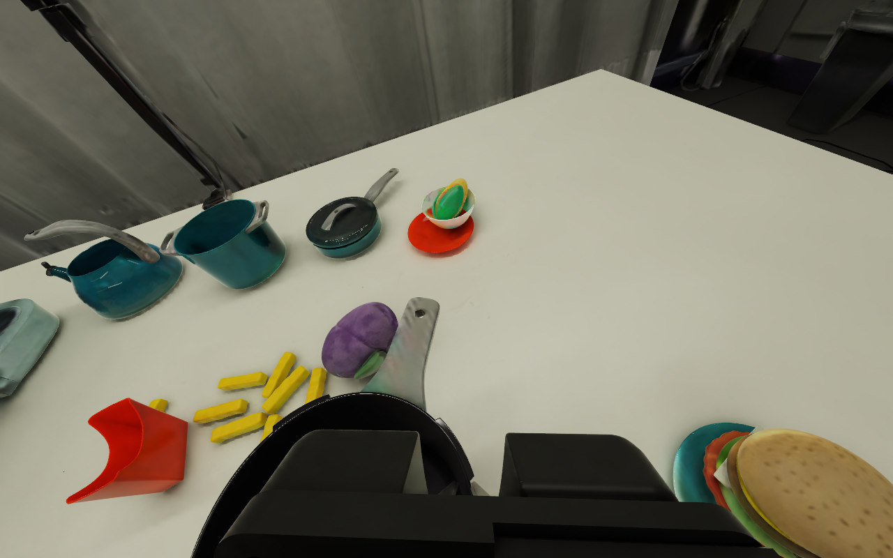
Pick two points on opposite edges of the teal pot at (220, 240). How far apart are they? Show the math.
Actual size ≈ 13.1 cm
Edges: (207, 209), (238, 289)
Size in the image = √((238 − 207)² + (289 − 209)²) = 86 px
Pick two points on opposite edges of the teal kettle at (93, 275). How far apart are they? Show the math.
Actual size ≈ 11.6 cm
Edges: (82, 301), (114, 228)
Size in the image = √((114 − 82)² + (301 − 228)²) = 80 px
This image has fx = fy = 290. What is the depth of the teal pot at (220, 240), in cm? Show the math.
Distance = focal length × actual size ÷ size in the image = 290 × 13.1 ÷ 86 = 44.2 cm
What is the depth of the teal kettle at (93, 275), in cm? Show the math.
Distance = focal length × actual size ÷ size in the image = 290 × 11.6 ÷ 80 = 42.0 cm
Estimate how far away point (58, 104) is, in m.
0.560
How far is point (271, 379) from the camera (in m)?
0.314
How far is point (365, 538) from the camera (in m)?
0.030
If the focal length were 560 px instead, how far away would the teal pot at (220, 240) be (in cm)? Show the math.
Distance = focal length × actual size ÷ size in the image = 560 × 13.1 ÷ 86 = 85.3 cm
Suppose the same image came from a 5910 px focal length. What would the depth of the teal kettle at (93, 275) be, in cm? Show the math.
Distance = focal length × actual size ÷ size in the image = 5910 × 11.6 ÷ 80 = 857.0 cm
